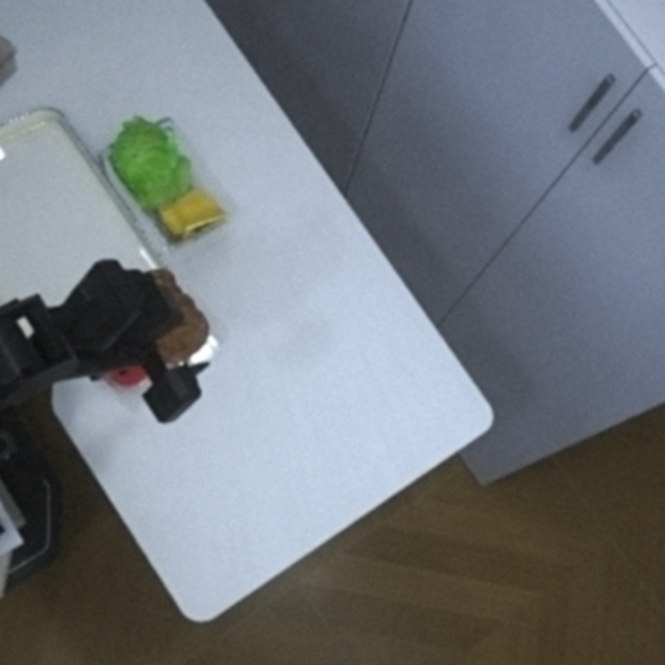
the green lettuce leaf located at x=147, y=144 width across: 105 millimetres.
